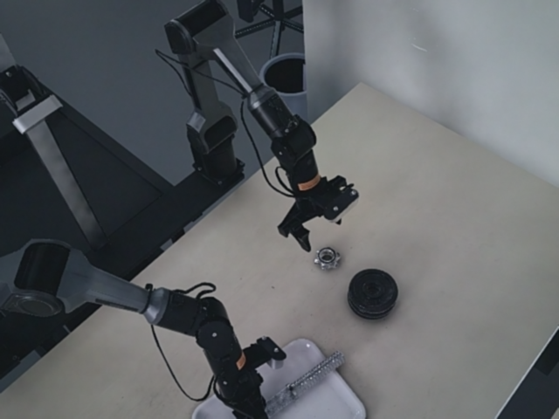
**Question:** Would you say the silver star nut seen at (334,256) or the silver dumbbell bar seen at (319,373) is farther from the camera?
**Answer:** The silver star nut

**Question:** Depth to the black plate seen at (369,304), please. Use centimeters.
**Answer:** Approx. 113.8 centimetres

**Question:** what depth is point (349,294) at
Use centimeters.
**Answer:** Approx. 115.3 centimetres

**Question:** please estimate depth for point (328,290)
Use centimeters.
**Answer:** Approx. 120.9 centimetres

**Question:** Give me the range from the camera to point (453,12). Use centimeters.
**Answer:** Approx. 122.8 centimetres

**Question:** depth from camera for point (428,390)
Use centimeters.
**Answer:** Approx. 107.3 centimetres

